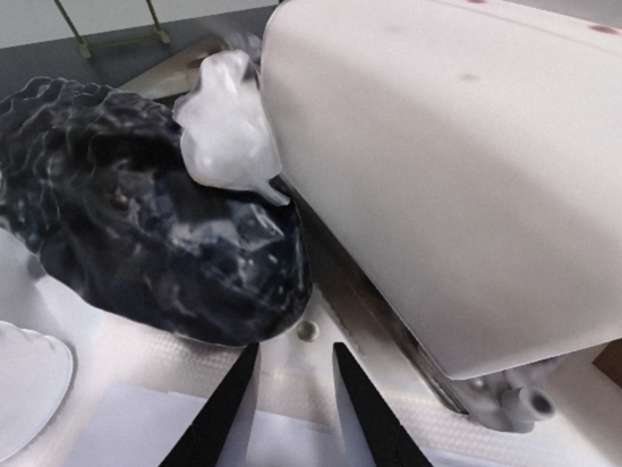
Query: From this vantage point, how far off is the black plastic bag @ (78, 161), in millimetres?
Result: Roughly 144mm
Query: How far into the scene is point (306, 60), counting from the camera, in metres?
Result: Roughly 0.102m
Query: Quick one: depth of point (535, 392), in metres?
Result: Roughly 0.114m
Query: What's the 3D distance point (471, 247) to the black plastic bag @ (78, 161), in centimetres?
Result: Roughly 21.0cm
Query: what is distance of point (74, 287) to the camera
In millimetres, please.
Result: Roughly 134mm
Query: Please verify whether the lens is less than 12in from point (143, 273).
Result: Yes
